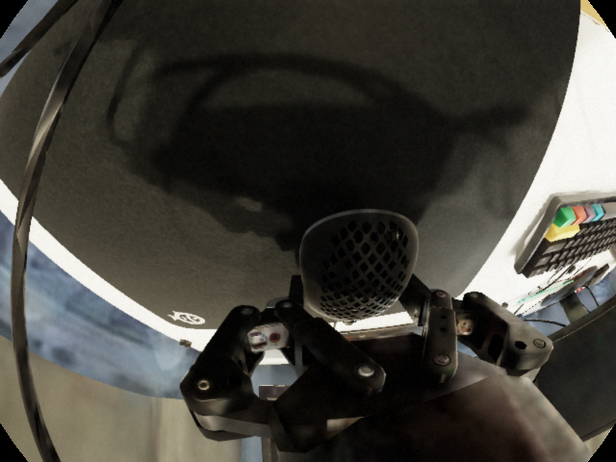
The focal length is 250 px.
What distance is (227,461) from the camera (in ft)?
1.156

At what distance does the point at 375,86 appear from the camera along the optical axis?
0.097 meters

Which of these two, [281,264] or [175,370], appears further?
[175,370]

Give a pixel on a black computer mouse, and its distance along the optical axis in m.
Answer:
(341, 250), 0.120 m

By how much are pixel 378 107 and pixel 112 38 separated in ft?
0.432

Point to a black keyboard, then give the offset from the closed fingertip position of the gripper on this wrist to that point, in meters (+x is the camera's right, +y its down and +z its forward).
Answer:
(569, 216), offset (0.207, -0.049, -0.029)

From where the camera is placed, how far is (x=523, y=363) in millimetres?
60

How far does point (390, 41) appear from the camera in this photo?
0.262ft

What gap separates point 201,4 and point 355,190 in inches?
5.00

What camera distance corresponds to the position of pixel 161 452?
0.914ft

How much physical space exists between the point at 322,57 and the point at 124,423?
0.453 m

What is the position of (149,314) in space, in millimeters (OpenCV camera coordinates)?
(-255, 134, 331)

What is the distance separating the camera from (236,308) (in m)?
0.110

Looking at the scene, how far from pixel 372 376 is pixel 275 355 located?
0.556 m

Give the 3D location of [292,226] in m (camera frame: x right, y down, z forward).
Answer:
(-0.011, -0.003, 0.171)

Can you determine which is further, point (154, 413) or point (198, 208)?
point (154, 413)

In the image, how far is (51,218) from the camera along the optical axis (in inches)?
5.76

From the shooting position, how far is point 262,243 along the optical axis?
7.27 inches

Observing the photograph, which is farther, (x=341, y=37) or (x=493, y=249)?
(x=493, y=249)
